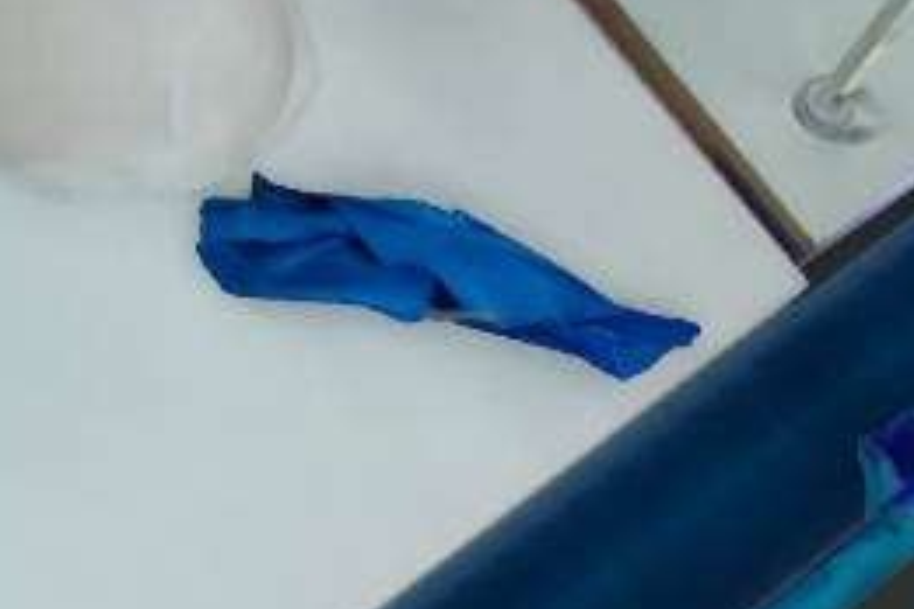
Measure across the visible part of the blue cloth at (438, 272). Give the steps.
True size ≈ 22.1 cm
Edges: (200, 221), (700, 329)
Size in the image = √((700 − 200)² + (329 − 221)²) = 512 px
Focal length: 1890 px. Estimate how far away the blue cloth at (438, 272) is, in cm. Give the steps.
Distance = focal length × true size / size in the image = 1890 × 22.1 / 512 = 81.6 cm
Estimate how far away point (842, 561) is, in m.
0.83
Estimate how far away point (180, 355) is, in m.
0.79
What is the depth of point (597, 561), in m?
1.02
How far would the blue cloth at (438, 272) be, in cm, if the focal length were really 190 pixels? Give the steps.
Distance = focal length × true size / size in the image = 190 × 22.1 / 512 = 8.2 cm
